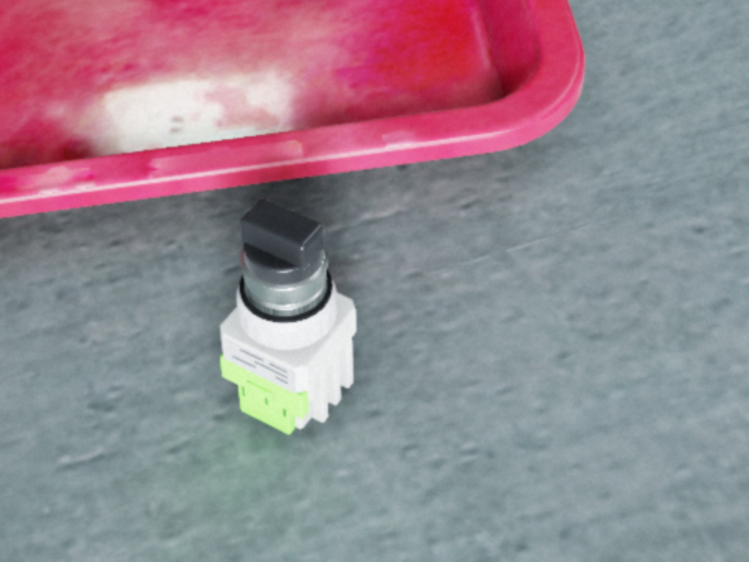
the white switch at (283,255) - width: 3.6 centimeters
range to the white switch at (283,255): 42.3 centimeters
